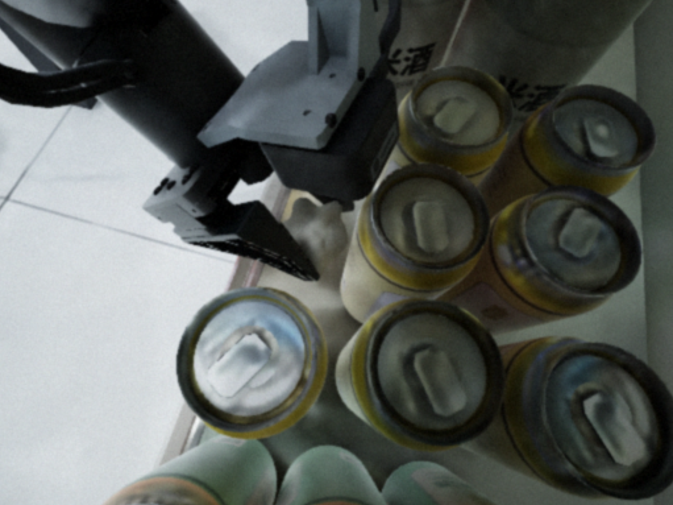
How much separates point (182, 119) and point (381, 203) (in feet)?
0.321

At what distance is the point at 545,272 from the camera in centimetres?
15.7

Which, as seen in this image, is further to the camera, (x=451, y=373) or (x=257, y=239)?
(x=257, y=239)

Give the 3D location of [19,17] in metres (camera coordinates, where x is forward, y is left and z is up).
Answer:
(0.125, 0.116, 0.086)

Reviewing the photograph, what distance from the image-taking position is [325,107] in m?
0.116

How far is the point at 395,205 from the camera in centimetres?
17.2

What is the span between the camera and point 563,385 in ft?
0.482

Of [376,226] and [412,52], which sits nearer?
[376,226]

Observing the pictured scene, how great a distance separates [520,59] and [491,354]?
193 millimetres

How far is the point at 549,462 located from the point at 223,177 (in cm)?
17.8

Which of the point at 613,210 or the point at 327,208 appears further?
the point at 327,208

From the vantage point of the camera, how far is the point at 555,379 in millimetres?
148

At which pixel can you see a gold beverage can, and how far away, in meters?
[590, 430], 0.141 meters

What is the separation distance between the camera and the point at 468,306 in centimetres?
22.1

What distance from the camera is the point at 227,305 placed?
153mm

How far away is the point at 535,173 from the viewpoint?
0.201 meters

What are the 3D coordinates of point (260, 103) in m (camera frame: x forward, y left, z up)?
(0.127, 0.028, 0.054)

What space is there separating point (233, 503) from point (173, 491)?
0.092 ft
